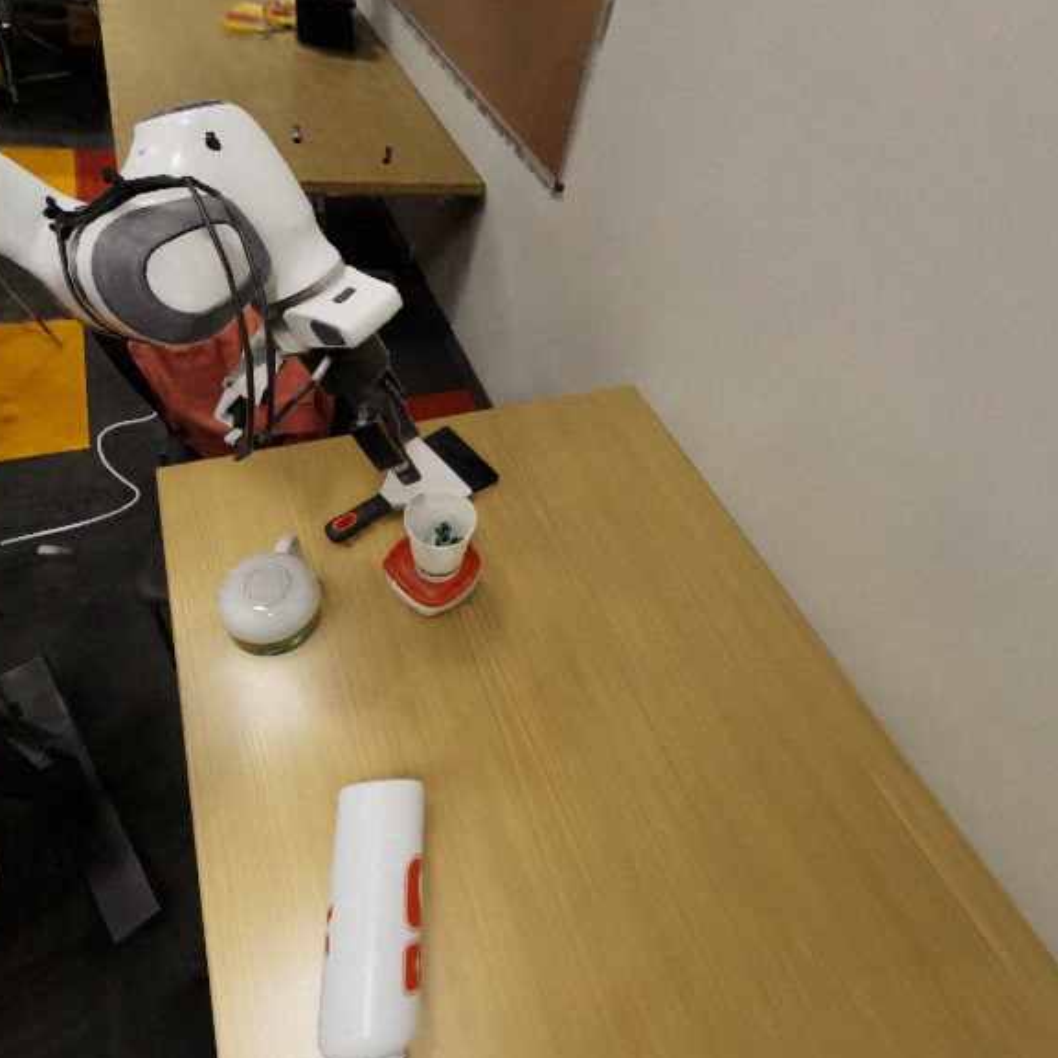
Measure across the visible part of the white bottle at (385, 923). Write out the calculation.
Real size ≈ 8.7 cm
Endpoints: (327, 923), (420, 924)
Apparent size = √((420 − 327)² + (924 − 923)²) = 93 px
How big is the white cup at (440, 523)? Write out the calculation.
Real size ≈ 12.2 cm
Endpoints: (440, 490), (440, 582)
Apparent size = 582 − 490 = 92 px
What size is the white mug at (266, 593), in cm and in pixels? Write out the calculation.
Real size ≈ 12.9 cm
Endpoints: (249, 558), (294, 648)
Apparent size = √((294 − 249)² + (648 − 558)²) = 101 px
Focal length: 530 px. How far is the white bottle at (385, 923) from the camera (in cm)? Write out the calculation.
Distance = focal length × real size / apparent size = 530 × 8.7 / 93 = 49.6 cm
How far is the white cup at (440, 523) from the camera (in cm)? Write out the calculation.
Distance = focal length × real size / apparent size = 530 × 12.2 / 92 = 70.3 cm
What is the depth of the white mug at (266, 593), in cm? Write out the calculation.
Distance = focal length × real size / apparent size = 530 × 12.9 / 101 = 67.7 cm
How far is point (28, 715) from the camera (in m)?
1.11
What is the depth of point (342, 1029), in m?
0.45
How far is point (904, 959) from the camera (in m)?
0.65
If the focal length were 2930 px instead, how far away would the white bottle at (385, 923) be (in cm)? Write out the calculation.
Distance = focal length × real size / apparent size = 2930 × 8.7 / 93 = 274.1 cm
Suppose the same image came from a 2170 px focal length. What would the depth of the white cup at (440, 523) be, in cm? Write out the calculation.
Distance = focal length × real size / apparent size = 2170 × 12.2 / 92 = 287.8 cm
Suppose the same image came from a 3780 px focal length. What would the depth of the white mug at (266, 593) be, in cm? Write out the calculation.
Distance = focal length × real size / apparent size = 3780 × 12.9 / 101 = 482.8 cm
